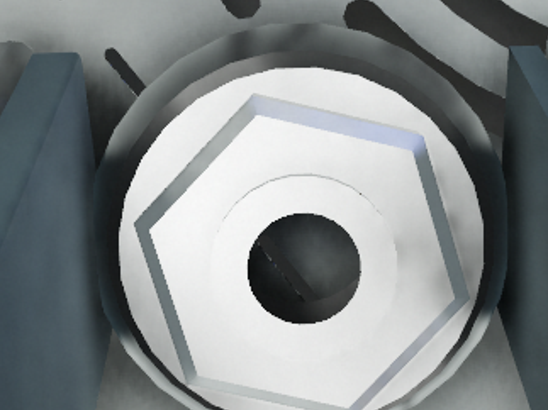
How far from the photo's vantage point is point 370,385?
0.07 meters

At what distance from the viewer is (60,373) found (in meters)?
0.06

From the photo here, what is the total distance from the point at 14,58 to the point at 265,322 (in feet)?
0.08

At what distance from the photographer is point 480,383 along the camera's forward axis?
88mm

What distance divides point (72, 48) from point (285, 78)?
0.02 meters

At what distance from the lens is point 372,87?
0.234ft

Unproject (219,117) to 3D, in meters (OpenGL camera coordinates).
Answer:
(-0.003, 0.006, -0.072)

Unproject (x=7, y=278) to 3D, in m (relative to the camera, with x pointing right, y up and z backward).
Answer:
(-0.013, -0.003, -0.053)

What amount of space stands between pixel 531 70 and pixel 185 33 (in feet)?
0.09

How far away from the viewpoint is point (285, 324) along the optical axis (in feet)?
0.22

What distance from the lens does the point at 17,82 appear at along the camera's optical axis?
0.07 m

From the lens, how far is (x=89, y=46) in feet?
0.28

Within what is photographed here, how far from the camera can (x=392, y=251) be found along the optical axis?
0.07 meters

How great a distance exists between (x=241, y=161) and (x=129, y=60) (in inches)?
0.81

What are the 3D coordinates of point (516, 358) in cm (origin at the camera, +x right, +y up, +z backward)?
(1.7, -1.1, -7.6)

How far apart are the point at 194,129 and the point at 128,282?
0.036ft

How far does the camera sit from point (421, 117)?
7.2cm
